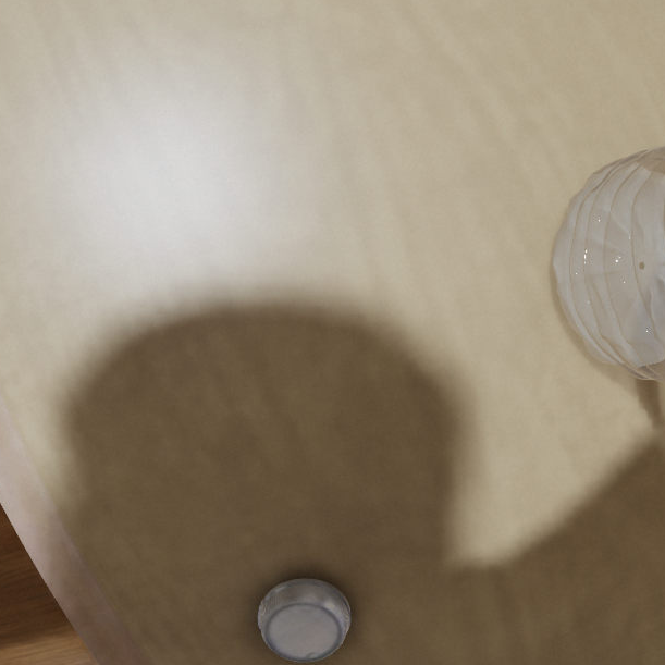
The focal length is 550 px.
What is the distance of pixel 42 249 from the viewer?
146 millimetres

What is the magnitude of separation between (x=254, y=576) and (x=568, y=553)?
0.345 ft

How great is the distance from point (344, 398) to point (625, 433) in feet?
0.310

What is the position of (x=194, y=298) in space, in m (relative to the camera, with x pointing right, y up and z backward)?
(-0.038, 0.010, -0.150)

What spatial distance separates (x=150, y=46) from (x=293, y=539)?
15.5 cm

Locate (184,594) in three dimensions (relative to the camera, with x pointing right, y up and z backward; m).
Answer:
(-0.047, -0.083, -0.158)

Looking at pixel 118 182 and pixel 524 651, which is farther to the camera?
pixel 524 651

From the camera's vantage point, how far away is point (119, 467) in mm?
153

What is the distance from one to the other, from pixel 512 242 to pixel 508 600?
0.384 feet

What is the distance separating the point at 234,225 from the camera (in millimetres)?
149

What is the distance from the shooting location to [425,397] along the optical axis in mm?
157

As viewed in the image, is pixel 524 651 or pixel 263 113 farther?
pixel 524 651

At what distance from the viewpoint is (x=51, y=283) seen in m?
0.147

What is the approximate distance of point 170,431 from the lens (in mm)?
153

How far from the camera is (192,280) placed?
0.150 m

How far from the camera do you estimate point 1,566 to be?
0.918m

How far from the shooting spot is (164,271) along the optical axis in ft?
0.490

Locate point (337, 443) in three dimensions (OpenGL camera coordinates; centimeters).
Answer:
(0.2, -3.2, -15.6)

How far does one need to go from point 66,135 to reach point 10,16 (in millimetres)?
52

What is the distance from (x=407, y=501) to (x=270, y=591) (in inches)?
2.03
